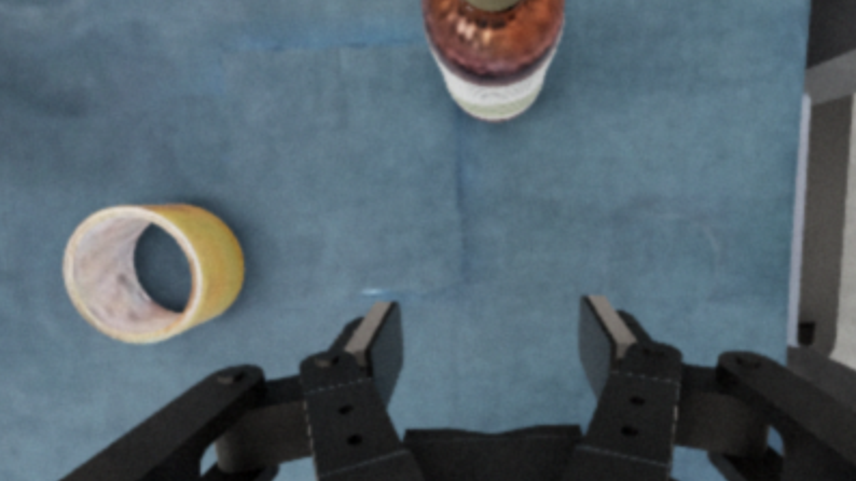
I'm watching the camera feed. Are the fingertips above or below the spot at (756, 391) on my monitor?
The fingertips appear above the spot at (756, 391) in the 2D image.

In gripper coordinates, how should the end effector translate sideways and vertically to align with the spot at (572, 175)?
To line the gripper up with the spot at (572, 175) in its own frame, it should move 63 mm to the right and 24 mm up.

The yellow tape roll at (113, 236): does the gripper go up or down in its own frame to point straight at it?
For pointing at the yellow tape roll at (113, 236), the required vertical shift in the tool frame is down.

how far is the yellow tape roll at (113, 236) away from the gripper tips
Around 328 mm, I'd say.

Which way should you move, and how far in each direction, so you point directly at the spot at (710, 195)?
Adjust 165 mm to the right and 10 mm up.

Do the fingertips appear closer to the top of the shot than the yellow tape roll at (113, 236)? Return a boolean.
False.

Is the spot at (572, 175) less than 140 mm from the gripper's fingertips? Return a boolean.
False

